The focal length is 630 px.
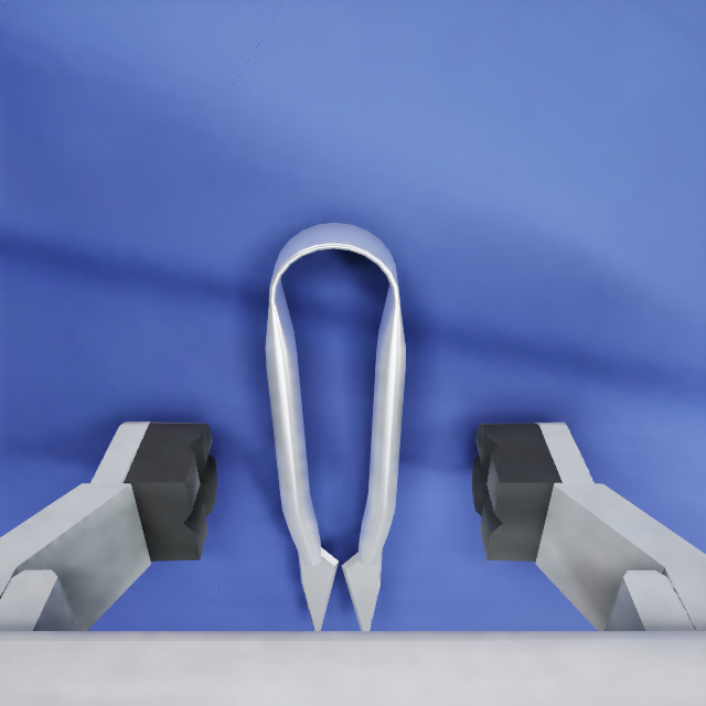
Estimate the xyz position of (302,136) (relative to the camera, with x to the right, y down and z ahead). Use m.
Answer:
(-0.007, -0.030, 0.086)

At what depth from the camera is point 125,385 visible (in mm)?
109

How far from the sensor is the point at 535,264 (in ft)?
0.317

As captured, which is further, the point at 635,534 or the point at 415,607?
the point at 415,607

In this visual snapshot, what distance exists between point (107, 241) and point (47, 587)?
0.049 metres

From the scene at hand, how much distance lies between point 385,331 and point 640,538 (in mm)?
45

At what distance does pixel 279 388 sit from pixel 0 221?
0.048 meters

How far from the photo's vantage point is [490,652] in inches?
2.45

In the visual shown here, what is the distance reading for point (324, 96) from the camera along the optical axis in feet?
0.274

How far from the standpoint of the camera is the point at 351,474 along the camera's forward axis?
120mm

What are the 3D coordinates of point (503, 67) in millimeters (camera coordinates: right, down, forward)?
(20, -37, 82)

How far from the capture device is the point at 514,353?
0.346 ft

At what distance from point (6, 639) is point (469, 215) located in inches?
3.06

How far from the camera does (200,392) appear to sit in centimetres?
11.0

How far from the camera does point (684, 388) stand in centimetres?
10.9

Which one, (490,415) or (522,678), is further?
(490,415)

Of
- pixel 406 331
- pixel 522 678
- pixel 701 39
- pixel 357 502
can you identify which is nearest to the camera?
pixel 522 678

